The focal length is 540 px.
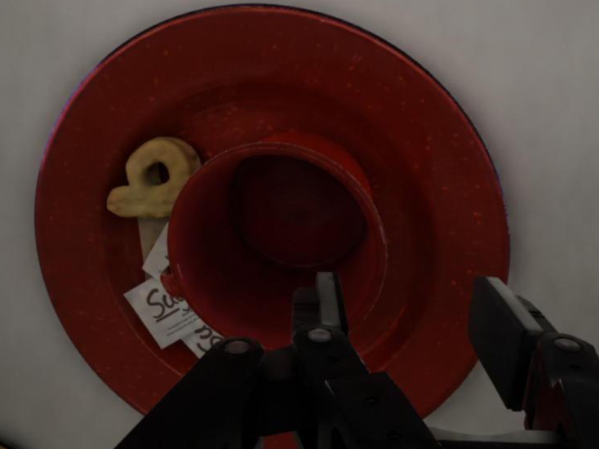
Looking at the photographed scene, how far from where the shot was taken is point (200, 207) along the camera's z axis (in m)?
0.248

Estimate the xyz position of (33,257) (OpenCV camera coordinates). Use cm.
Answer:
(-16.7, 2.1, 33.9)

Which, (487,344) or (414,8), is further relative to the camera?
(414,8)

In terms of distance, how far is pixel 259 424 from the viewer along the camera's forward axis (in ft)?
0.379

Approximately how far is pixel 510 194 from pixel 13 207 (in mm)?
289

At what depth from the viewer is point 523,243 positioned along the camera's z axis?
0.290 meters

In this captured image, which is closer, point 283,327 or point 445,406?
point 283,327

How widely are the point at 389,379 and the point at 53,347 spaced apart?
319 mm

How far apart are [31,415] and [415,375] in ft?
0.878

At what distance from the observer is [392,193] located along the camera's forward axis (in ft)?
0.952

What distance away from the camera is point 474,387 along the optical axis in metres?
0.320

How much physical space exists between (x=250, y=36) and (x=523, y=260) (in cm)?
18.4

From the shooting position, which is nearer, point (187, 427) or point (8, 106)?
point (187, 427)

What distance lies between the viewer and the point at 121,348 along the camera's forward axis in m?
0.328

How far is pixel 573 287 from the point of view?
0.962ft

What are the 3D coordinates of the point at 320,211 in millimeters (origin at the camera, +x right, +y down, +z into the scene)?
(11, -7, 295)

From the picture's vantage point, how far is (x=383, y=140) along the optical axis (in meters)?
0.274

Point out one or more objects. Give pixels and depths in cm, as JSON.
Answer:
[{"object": "ring cookie", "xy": [142, 175], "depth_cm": 29.3}]
